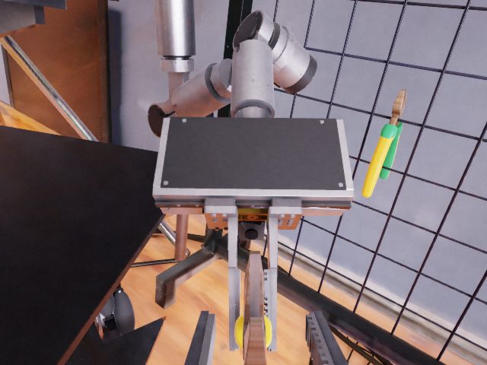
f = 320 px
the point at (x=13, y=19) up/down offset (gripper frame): Up by 7.1 inches
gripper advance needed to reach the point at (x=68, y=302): 2.9 inches
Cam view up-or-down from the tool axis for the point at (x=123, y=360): Down
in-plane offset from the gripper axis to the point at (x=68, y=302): Left by 5.2 inches, then down by 1.2 inches
